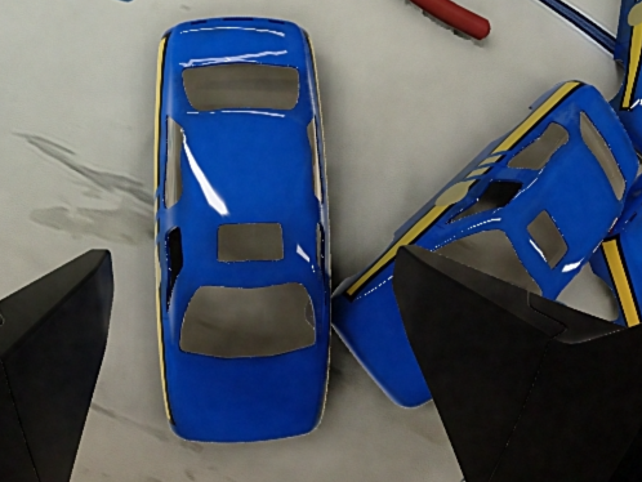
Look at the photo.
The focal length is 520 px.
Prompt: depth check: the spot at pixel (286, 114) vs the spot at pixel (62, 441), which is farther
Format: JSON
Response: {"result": "spot at pixel (286, 114)"}

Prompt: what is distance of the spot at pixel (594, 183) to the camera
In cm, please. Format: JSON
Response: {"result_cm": 15.6}

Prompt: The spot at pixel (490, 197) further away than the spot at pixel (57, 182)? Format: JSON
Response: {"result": true}

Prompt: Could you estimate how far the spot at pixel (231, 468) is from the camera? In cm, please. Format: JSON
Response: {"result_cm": 16.6}

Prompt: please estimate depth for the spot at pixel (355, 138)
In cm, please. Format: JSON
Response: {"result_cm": 17.2}

